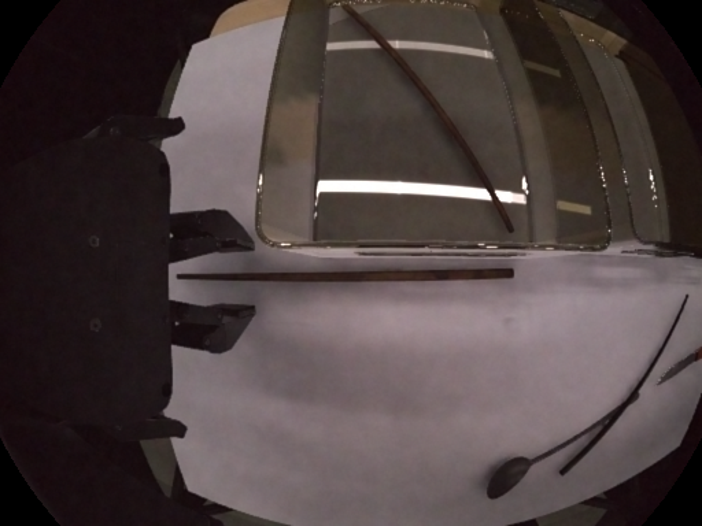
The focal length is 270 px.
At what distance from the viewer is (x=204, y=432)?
185 mm

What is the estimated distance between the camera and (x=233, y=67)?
0.19 m

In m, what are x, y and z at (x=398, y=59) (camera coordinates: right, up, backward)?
(0.036, 0.155, -0.162)

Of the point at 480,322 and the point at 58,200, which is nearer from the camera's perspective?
the point at 58,200

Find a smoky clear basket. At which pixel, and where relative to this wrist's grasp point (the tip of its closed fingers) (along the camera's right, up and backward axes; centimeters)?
(512, 82), offset (19.6, 14.6, 2.0)

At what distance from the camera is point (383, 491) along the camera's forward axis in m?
0.16

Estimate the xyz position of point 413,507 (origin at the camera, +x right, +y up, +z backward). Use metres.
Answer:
(0.053, -0.209, -0.159)

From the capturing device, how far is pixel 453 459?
15.8 centimetres

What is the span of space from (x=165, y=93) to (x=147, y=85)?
0.434 feet

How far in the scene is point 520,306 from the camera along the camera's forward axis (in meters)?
0.16

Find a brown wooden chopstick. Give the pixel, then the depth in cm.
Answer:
[487,273], 15.5 cm

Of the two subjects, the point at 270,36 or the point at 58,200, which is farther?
the point at 270,36

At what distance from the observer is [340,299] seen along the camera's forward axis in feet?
0.57

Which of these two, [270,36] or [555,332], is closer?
[555,332]

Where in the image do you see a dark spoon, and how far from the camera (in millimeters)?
(503, 474), 148 millimeters

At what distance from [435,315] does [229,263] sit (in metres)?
0.15

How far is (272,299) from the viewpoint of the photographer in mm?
179

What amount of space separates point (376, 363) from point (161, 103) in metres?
1.52

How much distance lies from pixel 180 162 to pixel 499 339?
0.951 ft

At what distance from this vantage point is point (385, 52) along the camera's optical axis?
0.556ft
